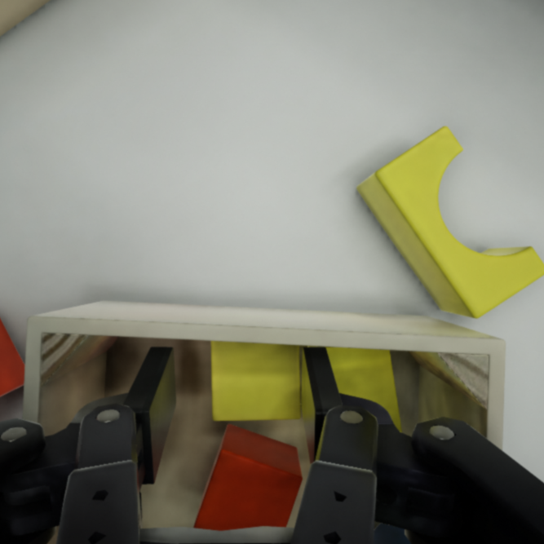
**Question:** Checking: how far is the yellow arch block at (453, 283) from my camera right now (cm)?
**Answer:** 16.3 cm

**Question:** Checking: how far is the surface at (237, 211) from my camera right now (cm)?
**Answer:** 19.3 cm

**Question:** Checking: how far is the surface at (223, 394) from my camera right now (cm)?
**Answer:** 16.1 cm

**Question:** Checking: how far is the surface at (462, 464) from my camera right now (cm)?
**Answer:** 9.5 cm

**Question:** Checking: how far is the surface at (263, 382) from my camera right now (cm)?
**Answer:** 16.1 cm

